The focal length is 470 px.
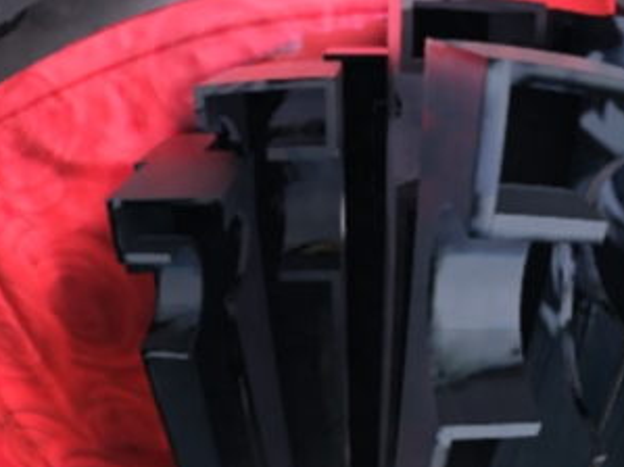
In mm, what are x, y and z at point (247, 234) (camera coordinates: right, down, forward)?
(-14, 0, 104)

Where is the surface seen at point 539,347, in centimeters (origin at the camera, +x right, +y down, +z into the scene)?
(3.5, 1.7, 6.6)

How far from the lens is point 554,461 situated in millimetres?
55

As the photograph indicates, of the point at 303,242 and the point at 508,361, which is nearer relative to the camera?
the point at 508,361

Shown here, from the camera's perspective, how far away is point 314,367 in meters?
0.131

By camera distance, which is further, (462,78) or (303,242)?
(303,242)

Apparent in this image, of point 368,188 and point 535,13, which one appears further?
point 368,188

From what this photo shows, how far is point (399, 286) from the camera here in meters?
0.085

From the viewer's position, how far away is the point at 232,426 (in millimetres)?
144

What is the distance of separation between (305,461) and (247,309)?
8.2cm

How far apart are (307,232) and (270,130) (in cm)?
2.5

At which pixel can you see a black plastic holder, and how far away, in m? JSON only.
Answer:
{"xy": [514, 428], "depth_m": 0.042}

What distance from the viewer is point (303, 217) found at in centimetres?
9.5

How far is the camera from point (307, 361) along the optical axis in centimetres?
13.0

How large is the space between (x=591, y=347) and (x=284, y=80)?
63 mm

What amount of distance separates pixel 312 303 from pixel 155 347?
0.141 ft

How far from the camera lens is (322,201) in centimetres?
9.5

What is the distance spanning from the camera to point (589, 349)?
6.3cm
